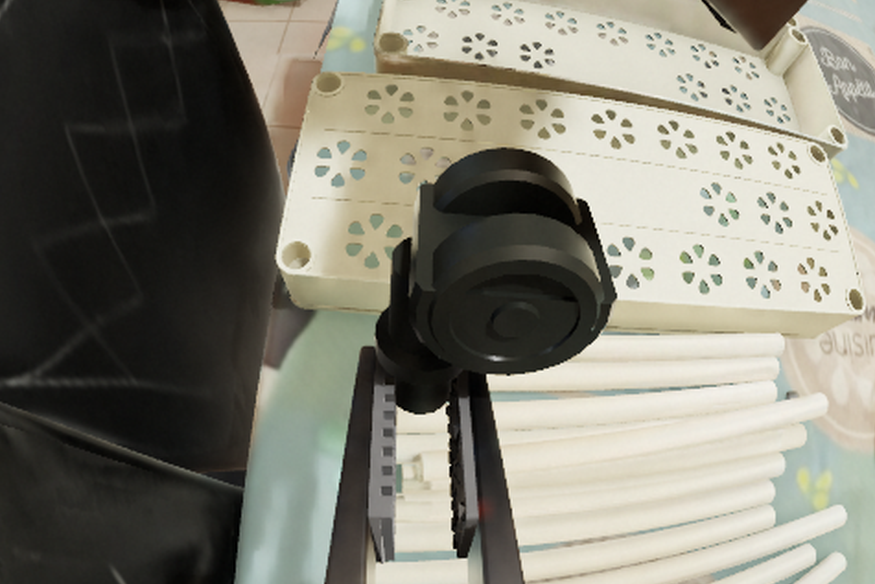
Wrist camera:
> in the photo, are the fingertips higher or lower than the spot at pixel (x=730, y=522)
higher
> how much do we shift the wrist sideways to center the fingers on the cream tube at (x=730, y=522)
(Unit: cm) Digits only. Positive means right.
17.7
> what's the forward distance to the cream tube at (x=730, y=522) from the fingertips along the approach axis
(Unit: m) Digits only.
0.017
